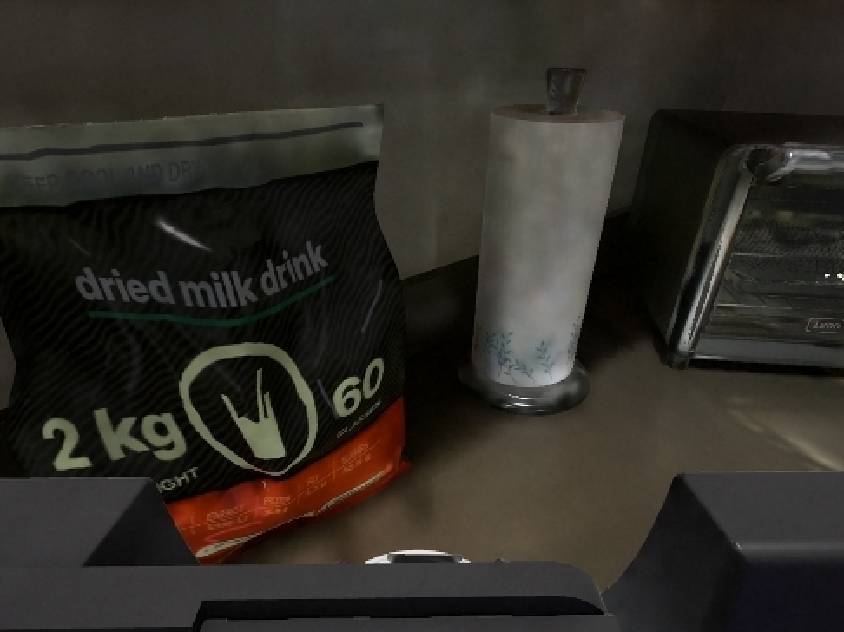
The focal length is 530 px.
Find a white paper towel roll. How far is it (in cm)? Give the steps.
Pixel: (521, 254)
Opposite edges: (535, 387), (558, 116)
Apparent size = √((558 − 535)² + (387 − 116)²) = 272 px
True size ≈ 28.0 cm
Depth = focal length × true size ÷ apparent size = 530 × 28.0 ÷ 272 = 54.6 cm
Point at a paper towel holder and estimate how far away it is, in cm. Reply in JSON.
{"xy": [572, 395], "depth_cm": 60.7}
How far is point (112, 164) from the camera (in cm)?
30.0
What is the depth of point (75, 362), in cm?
32.4
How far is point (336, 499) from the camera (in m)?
0.444
